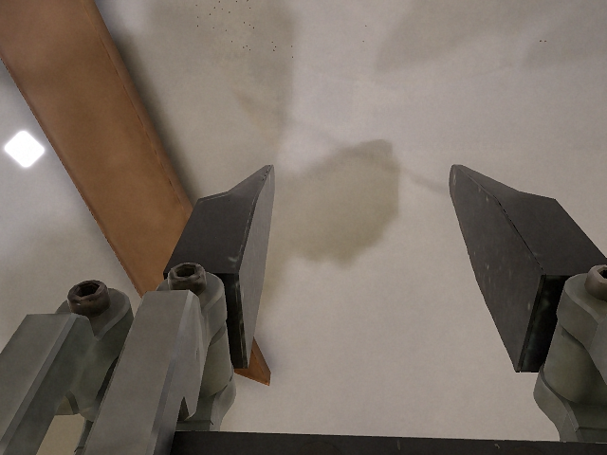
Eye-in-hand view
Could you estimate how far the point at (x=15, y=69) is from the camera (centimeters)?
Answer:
16.5 cm
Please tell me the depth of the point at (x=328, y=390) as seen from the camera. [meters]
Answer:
0.245 m
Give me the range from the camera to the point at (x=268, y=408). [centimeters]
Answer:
25.1 cm
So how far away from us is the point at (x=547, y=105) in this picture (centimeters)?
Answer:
17.7 cm
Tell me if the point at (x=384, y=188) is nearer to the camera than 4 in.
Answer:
no
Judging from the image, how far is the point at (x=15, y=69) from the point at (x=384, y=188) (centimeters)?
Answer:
13.2 cm
